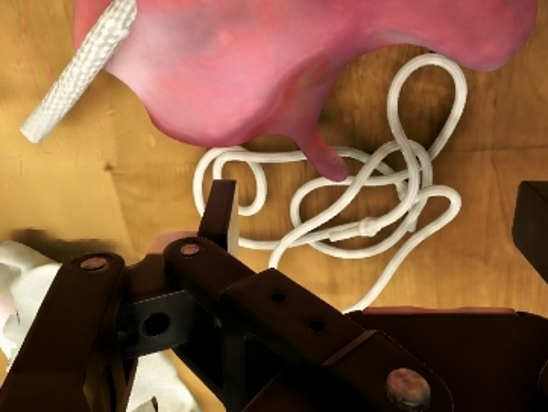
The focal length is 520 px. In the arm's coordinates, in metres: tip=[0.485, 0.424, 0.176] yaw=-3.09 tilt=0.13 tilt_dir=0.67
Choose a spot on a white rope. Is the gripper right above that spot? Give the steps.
White rope: pixel (102, 49)
Going straight down, the gripper lands at: (359, 75)
Error right in the image ≈ -0.119 m
Error up in the image ≈ 0.023 m
Image right, in the arm's axes = (cos(yaw), sin(yaw)) = (cos(-3.09), sin(-3.09)) = (-0.999, -0.052)
Image up, in the arm's axes = (-sin(yaw), cos(yaw)) = (0.052, -0.999)
Move = error right × image right + error up × image up = -0.119 × (-0.999, -0.052) + 0.023 × (0.052, -0.999) = (0.120, -0.017) m
New position = tip + move = (0.485, 0.424) + (0.120, -0.017) = (0.605, 0.407) m
Distance to move = √(0.120² + (-0.017)²) = 0.121 m
Lined up (within 0.02 m)? 0.121 ≥ 0.02, so no
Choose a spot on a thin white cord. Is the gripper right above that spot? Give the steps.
Thin white cord: pixel (412, 193)
Going straight down, the gripper lands at: (359, 75)
Error right in the image ≈ 0.030 m
Error up in the image ≈ -0.052 m
Image right, in the arm's axes = (cos(yaw), sin(yaw)) = (cos(-3.09), sin(-3.09)) = (-0.999, -0.052)
Image up, in the arm's axes = (-sin(yaw), cos(yaw)) = (0.052, -0.999)
Move = error right × image right + error up × image up = 0.030 × (-0.999, -0.052) + (-0.052) × (0.052, -0.999) = (-0.033, 0.050) m
New position = tip + move = (0.485, 0.424) + (-0.033, 0.050) = (0.452, 0.474) m
Distance to move = √((-0.033)² + 0.050²) = 0.060 m
Lined up (within 0.02 m)? 0.060 ≥ 0.02, so no
